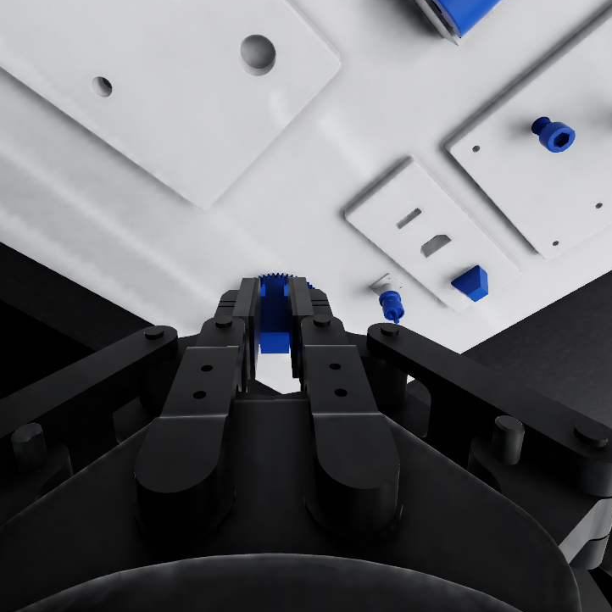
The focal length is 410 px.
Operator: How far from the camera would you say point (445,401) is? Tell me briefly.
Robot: Close to 9.8 centimeters.
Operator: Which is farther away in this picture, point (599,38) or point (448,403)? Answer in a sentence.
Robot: Point (599,38), it's more distant.
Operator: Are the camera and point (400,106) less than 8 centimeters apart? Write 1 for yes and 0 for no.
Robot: 0
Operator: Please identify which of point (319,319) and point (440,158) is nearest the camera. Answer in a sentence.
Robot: It looks like point (319,319) is nearer.
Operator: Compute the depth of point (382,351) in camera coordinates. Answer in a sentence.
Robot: I'd estimate 11.1 centimeters.
